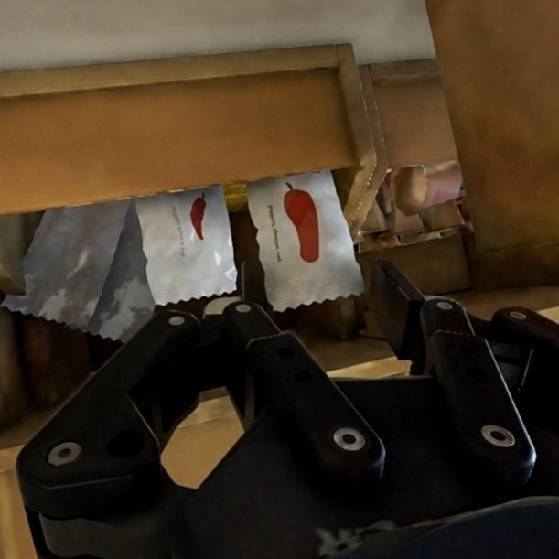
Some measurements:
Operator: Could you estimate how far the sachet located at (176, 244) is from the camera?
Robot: 182 millimeters
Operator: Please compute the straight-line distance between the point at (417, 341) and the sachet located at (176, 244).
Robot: 102 millimeters
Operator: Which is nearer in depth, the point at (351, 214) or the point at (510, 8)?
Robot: The point at (510, 8)
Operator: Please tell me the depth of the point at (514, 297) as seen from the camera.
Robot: 288 millimeters
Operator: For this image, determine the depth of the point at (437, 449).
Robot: 83 millimeters
